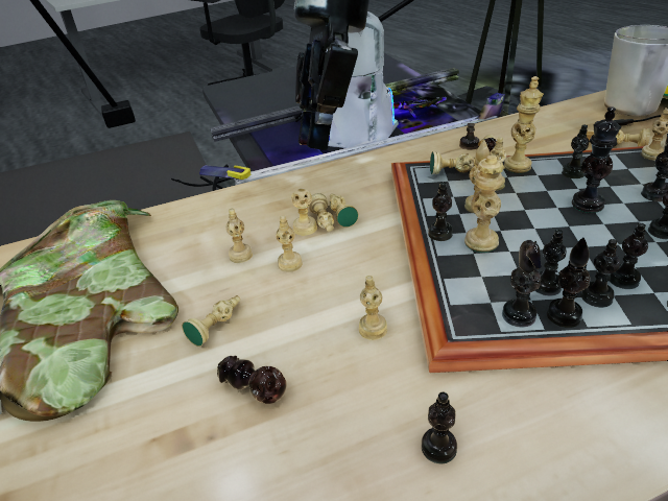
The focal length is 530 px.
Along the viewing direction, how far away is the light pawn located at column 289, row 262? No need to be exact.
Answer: 24 in
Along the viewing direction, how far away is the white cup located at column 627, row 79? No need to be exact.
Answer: 33 in
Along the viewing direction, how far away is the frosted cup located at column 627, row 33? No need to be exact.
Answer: 34 in
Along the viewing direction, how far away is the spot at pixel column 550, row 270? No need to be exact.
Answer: 20 in
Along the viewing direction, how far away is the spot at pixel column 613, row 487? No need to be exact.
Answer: 15 in
